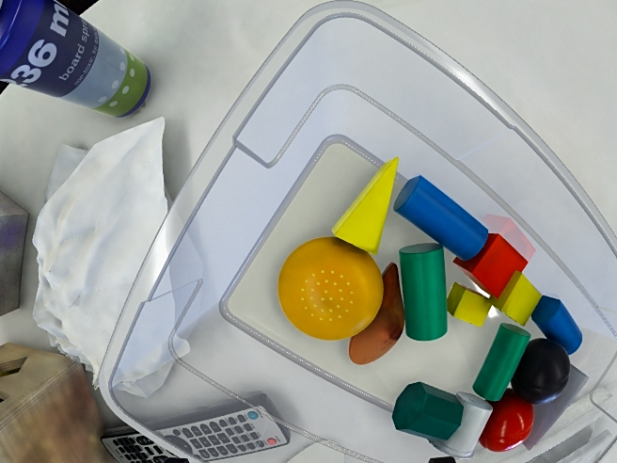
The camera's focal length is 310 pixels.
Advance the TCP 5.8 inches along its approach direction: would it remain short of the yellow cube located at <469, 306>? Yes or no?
no

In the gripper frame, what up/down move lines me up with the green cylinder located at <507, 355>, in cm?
down 4.1

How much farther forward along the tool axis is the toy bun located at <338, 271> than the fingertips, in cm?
11.0

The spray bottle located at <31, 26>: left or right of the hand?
left

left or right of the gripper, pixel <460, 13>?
right

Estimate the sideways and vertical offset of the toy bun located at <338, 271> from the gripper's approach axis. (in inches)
right 0.7 / up 1.1

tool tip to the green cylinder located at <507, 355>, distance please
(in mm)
186

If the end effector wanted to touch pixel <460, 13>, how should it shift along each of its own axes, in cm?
right 12.5 / up 22.3 / forward 16.2

